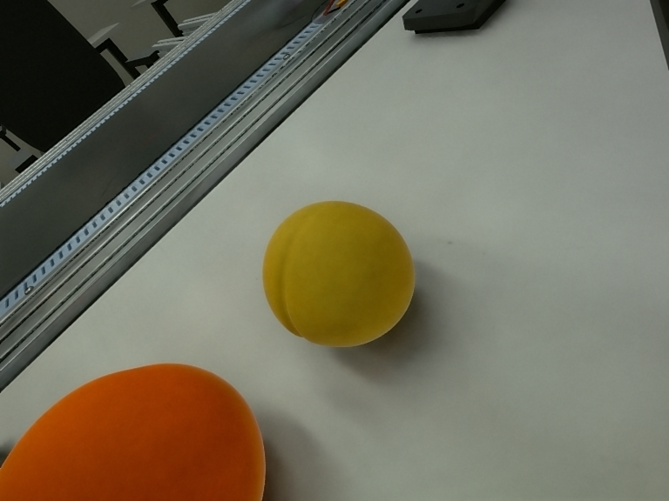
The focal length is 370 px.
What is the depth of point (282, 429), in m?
0.15
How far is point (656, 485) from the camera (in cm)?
9.7
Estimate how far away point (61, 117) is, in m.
1.46
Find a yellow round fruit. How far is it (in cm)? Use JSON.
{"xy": [322, 290], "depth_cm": 12.1}
